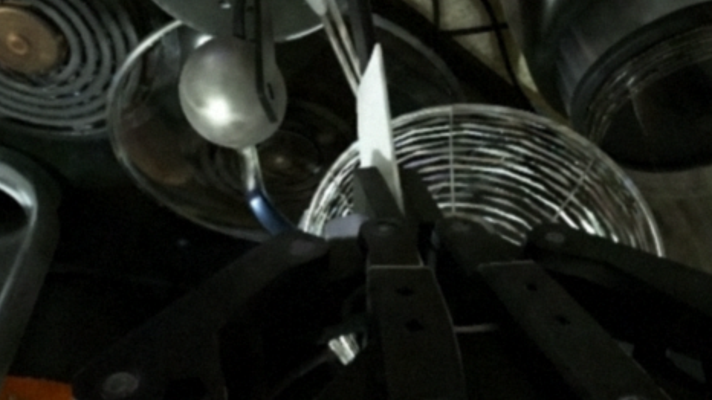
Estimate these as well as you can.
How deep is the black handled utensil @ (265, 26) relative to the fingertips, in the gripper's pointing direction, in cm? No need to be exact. 10 centimeters.
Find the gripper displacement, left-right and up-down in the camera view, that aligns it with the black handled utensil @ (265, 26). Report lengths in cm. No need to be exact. Left by 3 centimeters, then up by 4 centimeters.
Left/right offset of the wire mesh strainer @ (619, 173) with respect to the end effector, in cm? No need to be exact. Right by 11 centimeters.
